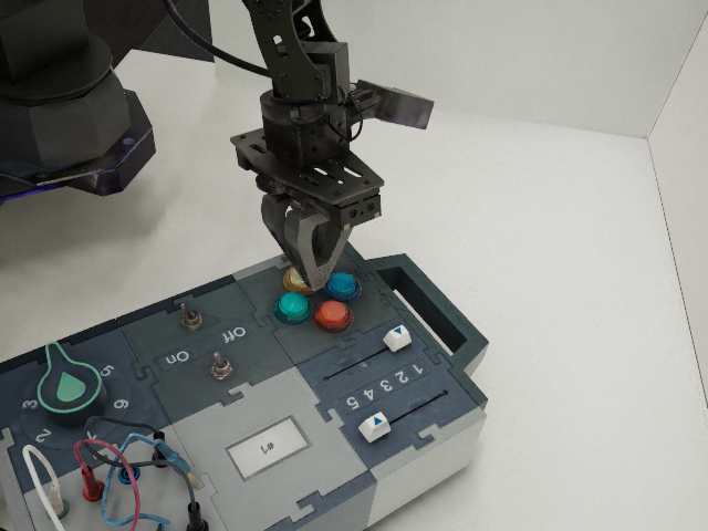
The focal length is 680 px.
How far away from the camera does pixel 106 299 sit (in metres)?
0.66

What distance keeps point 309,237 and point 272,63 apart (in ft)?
0.42

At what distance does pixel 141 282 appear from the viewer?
682mm

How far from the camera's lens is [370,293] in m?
0.58

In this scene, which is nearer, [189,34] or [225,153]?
[189,34]

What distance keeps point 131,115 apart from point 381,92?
30.4 centimetres

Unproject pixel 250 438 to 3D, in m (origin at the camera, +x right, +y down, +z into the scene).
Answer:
(-0.072, 0.121, 0.479)

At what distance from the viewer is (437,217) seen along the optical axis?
2.586ft

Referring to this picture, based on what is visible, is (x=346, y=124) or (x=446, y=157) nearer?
(x=346, y=124)

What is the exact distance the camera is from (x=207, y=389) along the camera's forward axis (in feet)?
1.65

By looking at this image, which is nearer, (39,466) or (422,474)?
(39,466)

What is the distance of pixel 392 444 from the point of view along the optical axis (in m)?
0.48

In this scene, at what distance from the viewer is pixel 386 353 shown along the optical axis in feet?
1.76

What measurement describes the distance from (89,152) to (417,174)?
1.264ft

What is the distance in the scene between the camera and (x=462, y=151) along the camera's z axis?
88.3cm

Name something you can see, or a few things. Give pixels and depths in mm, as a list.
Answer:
- black cable (157,462): 386 mm
- white cable (55,520): 347 mm
- blue cable (111,472): 424 mm

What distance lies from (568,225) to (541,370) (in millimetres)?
221

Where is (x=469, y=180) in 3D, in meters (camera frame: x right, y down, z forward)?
(0.142, -0.104, 0.841)
